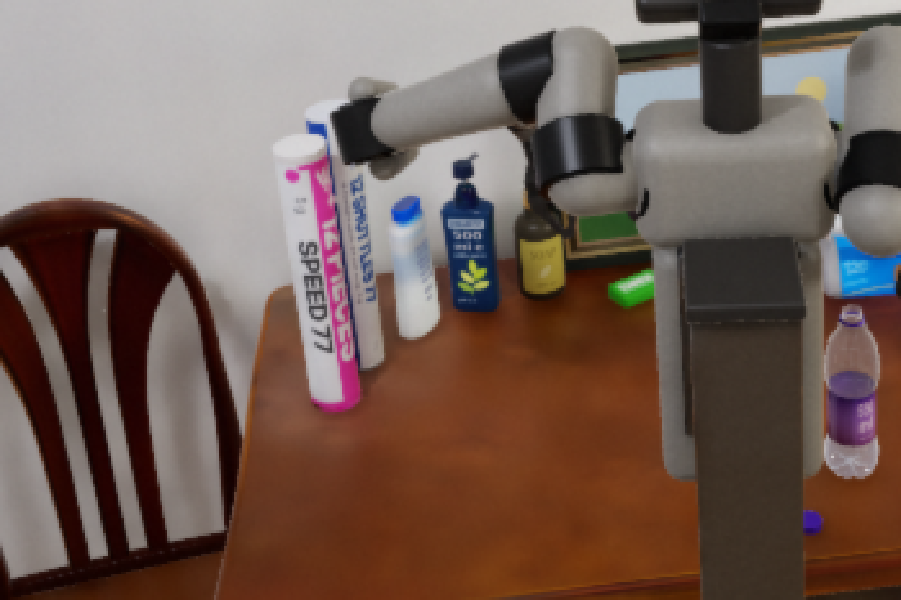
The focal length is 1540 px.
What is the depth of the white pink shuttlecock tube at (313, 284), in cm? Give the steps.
Actual size ~ 6.6 cm
Opposite edges: (293, 287), (344, 280)
Apparent size = sqrt((344 - 293)**2 + (287 - 280)**2) = 51 px
Distance from the camera = focal length * actual size / apparent size = 1540 * 6.6 / 51 = 199.3 cm
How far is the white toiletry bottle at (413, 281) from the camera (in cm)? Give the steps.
Actual size ~ 20.9 cm
Opposite edges: (402, 198), (421, 337)
Apparent size = sqrt((421 - 402)**2 + (337 - 198)**2) = 140 px
Distance from the camera = focal length * actual size / apparent size = 1540 * 20.9 / 140 = 229.9 cm
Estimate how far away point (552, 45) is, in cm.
157.3
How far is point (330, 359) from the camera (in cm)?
203.2
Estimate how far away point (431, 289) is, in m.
2.217
